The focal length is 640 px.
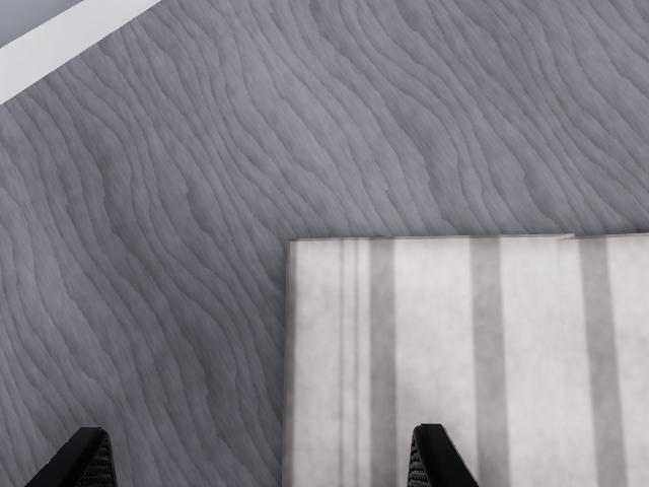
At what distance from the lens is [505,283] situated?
0.160 m

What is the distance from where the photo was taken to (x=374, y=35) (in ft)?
0.601

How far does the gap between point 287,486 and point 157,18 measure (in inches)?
5.47

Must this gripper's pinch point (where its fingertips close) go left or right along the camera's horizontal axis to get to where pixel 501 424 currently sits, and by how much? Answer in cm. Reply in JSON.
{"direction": "right", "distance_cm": 5.5}

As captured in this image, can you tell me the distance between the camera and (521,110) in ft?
0.568

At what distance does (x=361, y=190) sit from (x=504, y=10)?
0.065 meters

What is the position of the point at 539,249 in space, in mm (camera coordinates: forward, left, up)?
(161, -54, -1)

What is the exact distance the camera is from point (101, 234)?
0.183 meters

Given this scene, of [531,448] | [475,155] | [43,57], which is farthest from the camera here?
[43,57]

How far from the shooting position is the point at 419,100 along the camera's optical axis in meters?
0.177

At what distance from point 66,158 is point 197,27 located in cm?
5.5

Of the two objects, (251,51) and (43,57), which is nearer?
(251,51)

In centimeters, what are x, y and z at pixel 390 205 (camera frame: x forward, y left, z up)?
(17.3, -1.8, 1.0)

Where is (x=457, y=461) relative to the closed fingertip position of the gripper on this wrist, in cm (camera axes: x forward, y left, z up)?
(-1.7, -3.6, 0.6)

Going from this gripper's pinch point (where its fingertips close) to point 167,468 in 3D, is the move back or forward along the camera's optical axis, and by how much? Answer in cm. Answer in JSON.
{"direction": "forward", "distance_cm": 3.7}

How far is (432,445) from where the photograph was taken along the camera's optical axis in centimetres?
11.7

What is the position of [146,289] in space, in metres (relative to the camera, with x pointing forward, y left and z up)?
(0.178, 0.049, -0.013)

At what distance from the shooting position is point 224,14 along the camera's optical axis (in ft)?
0.627

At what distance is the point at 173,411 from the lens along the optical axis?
17.0 cm

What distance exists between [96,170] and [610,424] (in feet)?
0.499

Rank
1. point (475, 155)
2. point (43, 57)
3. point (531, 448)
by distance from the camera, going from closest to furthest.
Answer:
point (531, 448)
point (475, 155)
point (43, 57)

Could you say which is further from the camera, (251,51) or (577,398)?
(251,51)

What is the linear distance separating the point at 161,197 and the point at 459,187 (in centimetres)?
8.3

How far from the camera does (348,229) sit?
17.3 centimetres

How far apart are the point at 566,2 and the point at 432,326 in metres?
0.097

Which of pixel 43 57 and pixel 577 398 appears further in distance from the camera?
pixel 43 57

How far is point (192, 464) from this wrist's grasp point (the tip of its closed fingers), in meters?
0.044
